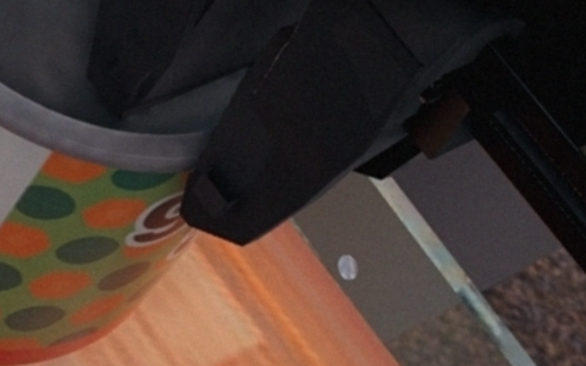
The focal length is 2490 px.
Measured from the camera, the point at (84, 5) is 292 millimetres away.
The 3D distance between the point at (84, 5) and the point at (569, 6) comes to 82 millimetres.
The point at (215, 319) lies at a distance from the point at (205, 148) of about 110 millimetres.
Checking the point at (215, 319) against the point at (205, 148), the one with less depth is the point at (205, 148).
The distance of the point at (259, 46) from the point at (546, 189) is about 54 millimetres.
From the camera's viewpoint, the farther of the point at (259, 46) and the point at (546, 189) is the point at (259, 46).
